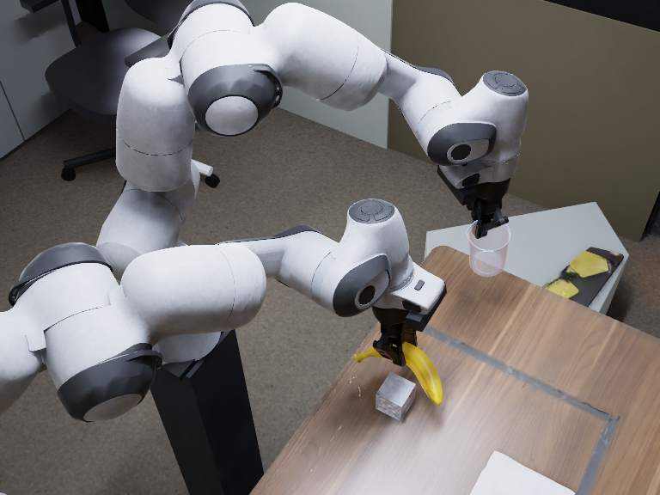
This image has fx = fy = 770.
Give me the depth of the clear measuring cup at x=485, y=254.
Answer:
Somewhere near 1.40 m.
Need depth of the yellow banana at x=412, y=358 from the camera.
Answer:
Somewhere near 1.35 m.
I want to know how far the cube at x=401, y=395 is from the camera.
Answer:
Roughly 1.35 m from the viewpoint.
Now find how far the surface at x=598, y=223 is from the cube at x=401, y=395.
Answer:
Around 1.35 m, point to point.
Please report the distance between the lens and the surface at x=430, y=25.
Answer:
2.68 m from the camera.
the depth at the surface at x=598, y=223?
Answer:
Maybe 2.43 m.
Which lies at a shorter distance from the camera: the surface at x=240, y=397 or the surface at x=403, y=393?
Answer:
The surface at x=403, y=393 is closer.
